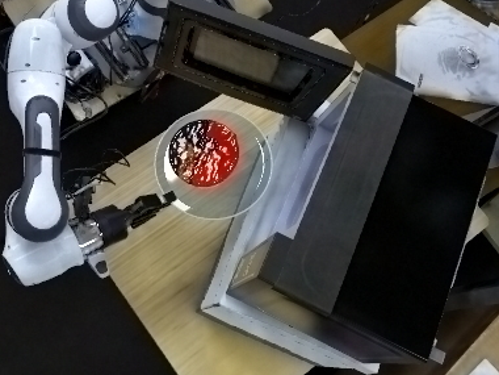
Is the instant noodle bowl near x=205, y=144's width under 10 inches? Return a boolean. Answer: True
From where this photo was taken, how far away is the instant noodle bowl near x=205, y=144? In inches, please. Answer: About 49.4 inches
